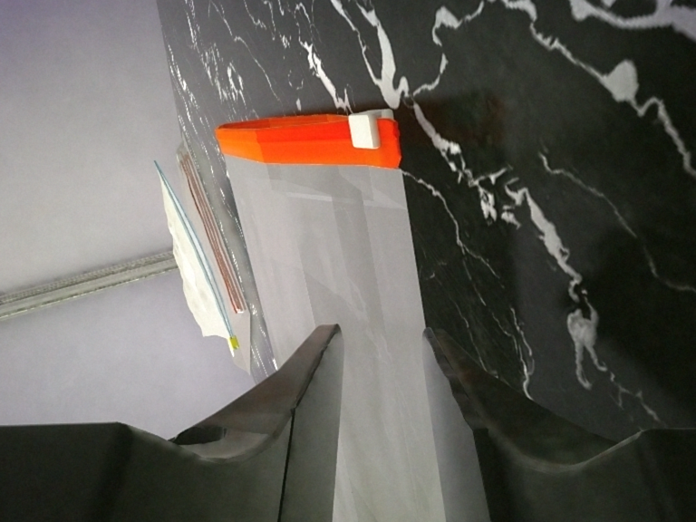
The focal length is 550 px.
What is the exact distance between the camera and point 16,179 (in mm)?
767

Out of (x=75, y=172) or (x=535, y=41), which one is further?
(x=75, y=172)

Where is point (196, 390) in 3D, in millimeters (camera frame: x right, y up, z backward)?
(-239, -203, -869)

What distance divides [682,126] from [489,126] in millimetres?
53

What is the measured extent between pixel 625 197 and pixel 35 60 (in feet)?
2.404

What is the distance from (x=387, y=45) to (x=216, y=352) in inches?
31.47

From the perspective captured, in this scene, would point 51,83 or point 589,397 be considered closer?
point 589,397

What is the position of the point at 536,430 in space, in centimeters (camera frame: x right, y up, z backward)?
(2.7, -2.4, -7.9)

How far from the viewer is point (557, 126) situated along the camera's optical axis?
11.9 centimetres

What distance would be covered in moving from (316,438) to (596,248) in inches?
2.80

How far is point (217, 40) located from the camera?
0.403 meters

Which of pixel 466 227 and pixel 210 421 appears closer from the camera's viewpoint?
pixel 210 421

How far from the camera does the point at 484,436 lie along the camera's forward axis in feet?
0.266

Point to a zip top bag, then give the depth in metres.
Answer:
(198, 285), 0.725 metres

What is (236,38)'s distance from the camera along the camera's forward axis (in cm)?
35.1

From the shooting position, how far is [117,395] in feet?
2.793

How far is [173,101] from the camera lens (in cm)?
77.7

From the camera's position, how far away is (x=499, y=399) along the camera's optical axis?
0.308ft
